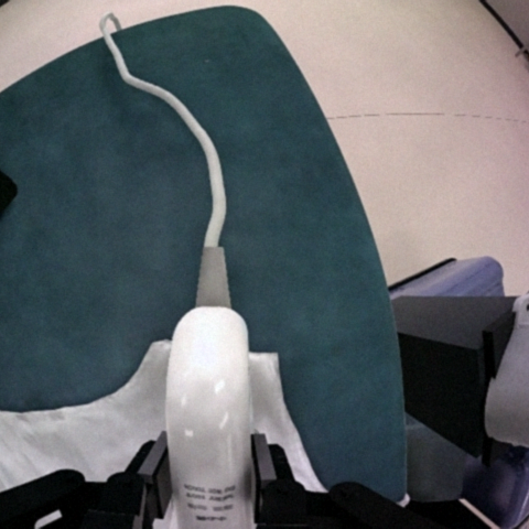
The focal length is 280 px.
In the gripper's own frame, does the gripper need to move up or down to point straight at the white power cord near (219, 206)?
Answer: up
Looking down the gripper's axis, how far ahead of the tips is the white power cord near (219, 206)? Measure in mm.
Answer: 15
